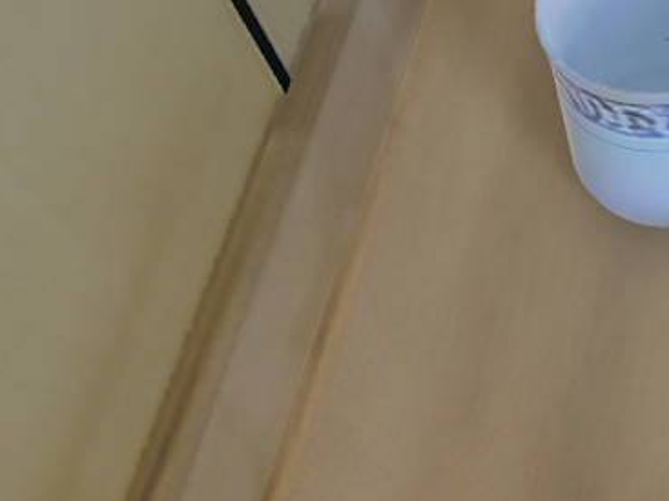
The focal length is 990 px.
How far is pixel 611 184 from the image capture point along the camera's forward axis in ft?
1.23

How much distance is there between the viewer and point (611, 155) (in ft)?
1.17

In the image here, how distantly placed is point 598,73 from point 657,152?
0.08m

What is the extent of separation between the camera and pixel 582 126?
0.35 m

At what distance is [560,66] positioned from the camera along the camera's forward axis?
1.076 ft

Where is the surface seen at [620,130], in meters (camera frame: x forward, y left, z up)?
(0.338, -0.097, 0.041)

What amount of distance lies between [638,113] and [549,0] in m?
0.06

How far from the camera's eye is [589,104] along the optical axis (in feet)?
1.10

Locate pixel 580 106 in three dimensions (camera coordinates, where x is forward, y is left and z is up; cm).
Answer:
(34.2, -8.5, 5.0)

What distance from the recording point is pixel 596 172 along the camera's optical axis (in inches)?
14.77

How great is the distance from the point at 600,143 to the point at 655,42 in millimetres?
77

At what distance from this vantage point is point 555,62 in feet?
1.08

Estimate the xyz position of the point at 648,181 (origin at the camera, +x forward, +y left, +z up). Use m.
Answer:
(0.359, -0.114, 0.025)

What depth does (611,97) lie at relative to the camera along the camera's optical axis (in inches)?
12.61

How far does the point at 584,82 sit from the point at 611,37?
0.278ft

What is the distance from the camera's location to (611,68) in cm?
41.0

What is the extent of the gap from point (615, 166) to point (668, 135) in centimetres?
3.1
